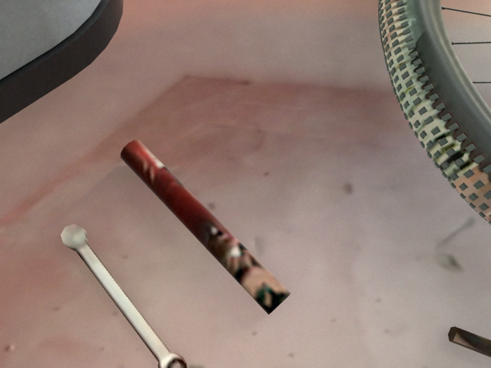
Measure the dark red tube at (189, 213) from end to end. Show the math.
Real span ~ 23.2 cm
Endpoints: (124, 147), (280, 304)
Apparent span = sqrt((280 - 124)**2 + (304 - 147)**2) = 221 px
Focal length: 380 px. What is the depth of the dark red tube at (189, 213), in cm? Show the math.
Depth = focal length * real span / apparent span = 380 * 23.2 / 221 = 39.9 cm
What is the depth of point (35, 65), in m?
0.40
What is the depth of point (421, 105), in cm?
38.6
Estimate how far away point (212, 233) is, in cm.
37.9
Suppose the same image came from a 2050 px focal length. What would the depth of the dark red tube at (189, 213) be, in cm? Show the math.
Depth = focal length * real span / apparent span = 2050 * 23.2 / 221 = 215.2 cm
